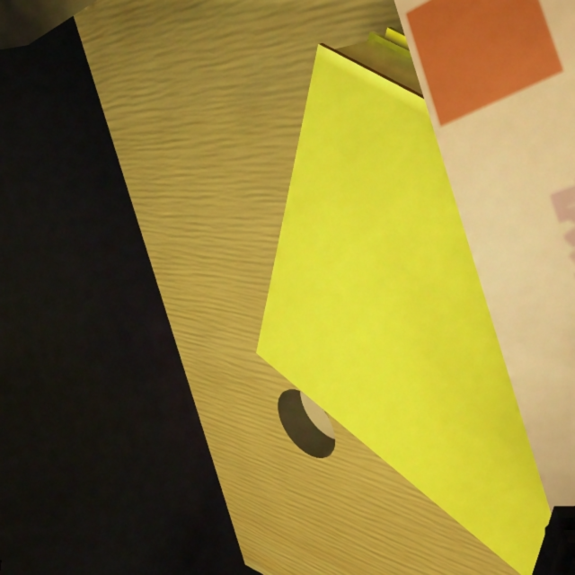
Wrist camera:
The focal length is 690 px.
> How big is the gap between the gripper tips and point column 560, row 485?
101 millimeters.
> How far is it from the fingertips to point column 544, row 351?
103 millimeters.
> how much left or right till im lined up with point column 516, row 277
Right by 62 millimeters.
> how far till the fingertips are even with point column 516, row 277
88 millimeters.
